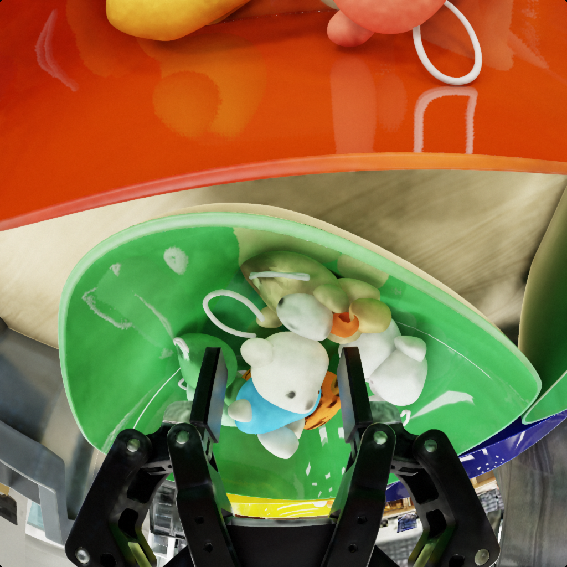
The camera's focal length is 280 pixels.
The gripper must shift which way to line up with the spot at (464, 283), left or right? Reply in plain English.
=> The answer is right.
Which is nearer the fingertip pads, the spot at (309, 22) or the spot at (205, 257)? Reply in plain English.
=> The spot at (205, 257) is nearer.
